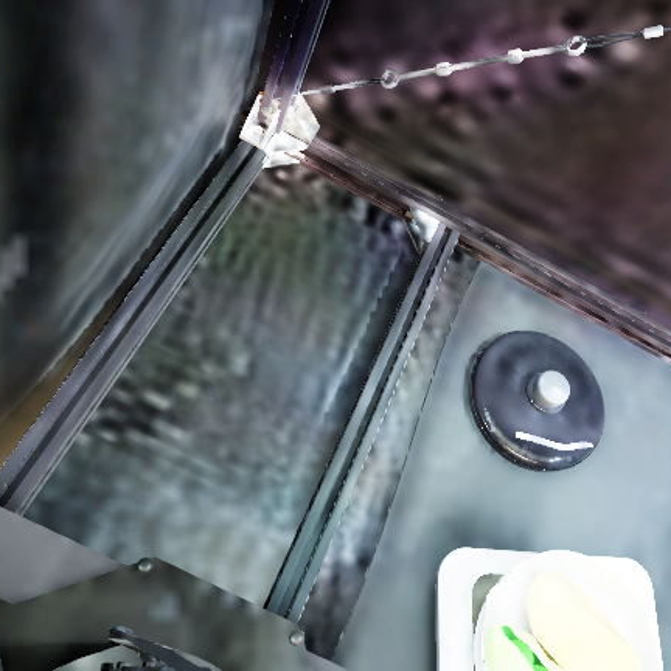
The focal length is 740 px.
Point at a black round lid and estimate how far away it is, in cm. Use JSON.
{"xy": [544, 399], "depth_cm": 53.7}
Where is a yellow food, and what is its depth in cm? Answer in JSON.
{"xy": [580, 631], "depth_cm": 42.3}
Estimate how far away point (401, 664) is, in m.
0.448
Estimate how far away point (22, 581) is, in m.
0.366
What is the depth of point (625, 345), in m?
0.624
